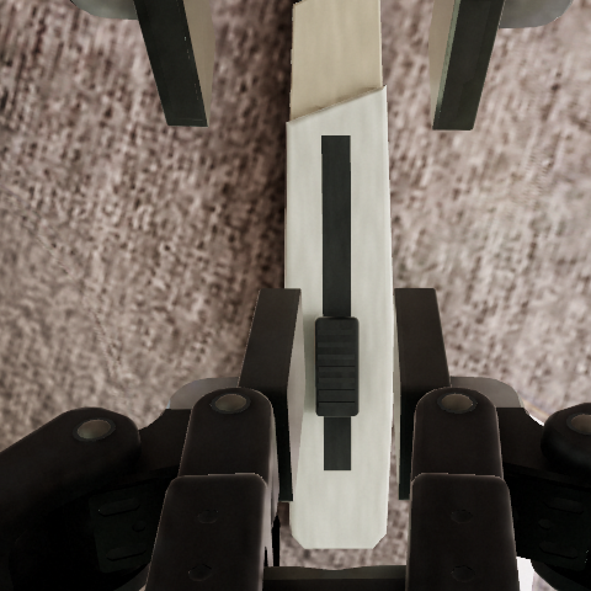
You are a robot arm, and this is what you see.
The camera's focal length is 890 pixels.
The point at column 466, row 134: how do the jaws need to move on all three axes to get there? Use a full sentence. The three-part move needed to put the fingertips on the point at column 466, row 134 is 1.1 in right, 0.9 in up and 2.5 in forward.
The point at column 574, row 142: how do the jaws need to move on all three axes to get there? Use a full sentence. The three-part move needed to put the fingertips on the point at column 574, row 142 is 2.2 in right, 0.9 in up and 2.5 in forward.
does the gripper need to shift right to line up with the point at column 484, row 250 yep
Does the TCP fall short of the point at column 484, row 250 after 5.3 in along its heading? nope
